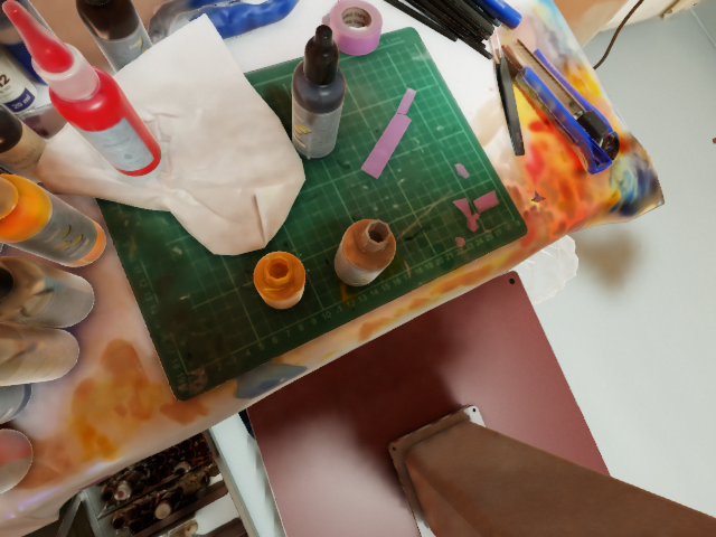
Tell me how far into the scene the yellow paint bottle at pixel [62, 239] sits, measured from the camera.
Roughly 207 mm.

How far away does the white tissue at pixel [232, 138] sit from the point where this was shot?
Roughly 266 mm.

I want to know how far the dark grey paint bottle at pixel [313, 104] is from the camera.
Roughly 221 mm.

